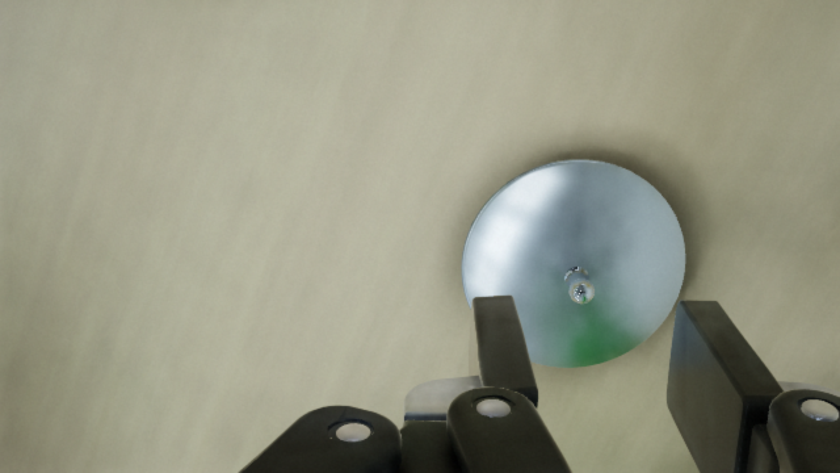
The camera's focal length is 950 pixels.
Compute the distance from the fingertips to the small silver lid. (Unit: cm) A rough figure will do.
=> 4 cm
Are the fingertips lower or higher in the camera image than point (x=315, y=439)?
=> Higher
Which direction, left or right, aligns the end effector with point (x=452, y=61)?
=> Left
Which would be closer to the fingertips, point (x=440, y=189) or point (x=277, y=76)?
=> Point (x=440, y=189)
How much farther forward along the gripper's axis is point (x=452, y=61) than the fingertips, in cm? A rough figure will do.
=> 6 cm
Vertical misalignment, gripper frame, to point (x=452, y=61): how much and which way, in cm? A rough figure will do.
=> 4 cm up
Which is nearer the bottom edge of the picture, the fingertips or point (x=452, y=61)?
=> The fingertips
